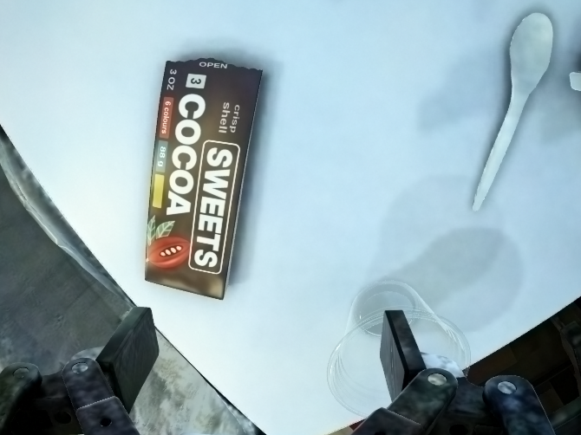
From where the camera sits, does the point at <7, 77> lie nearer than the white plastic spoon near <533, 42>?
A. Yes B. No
B
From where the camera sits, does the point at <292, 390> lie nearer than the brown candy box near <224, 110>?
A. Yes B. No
B
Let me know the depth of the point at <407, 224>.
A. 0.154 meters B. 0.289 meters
B
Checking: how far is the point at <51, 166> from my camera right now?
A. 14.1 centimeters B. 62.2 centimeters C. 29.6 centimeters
C
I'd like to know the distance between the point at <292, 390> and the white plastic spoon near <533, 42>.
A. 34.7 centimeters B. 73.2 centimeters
A
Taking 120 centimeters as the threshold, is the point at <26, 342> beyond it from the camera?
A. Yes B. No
B
